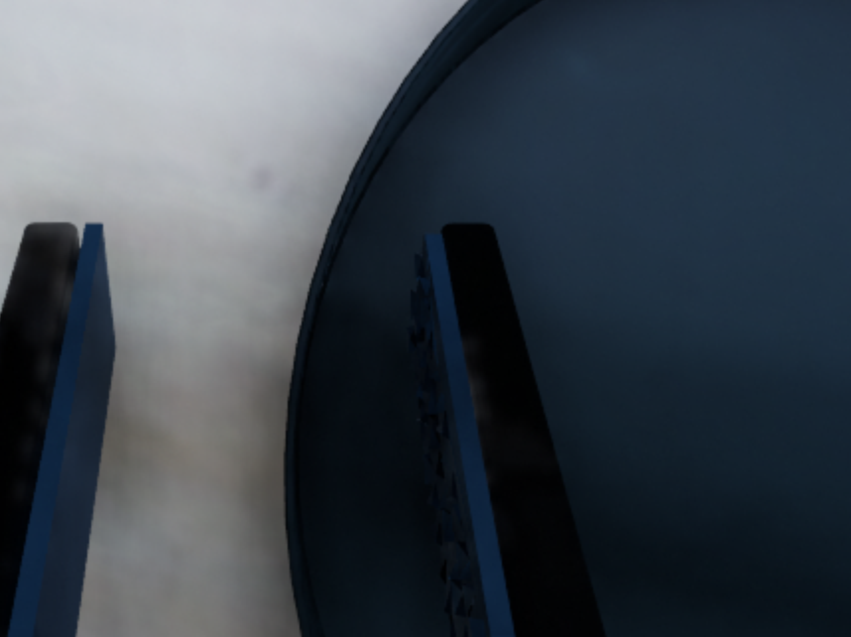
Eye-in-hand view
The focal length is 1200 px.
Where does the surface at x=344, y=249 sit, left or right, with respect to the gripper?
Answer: right
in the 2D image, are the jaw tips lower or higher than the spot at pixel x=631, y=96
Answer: lower
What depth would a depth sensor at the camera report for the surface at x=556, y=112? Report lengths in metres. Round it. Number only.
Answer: 0.16
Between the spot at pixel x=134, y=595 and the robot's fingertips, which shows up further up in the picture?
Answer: the robot's fingertips
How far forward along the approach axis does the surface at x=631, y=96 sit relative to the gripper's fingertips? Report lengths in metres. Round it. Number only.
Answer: 0.03
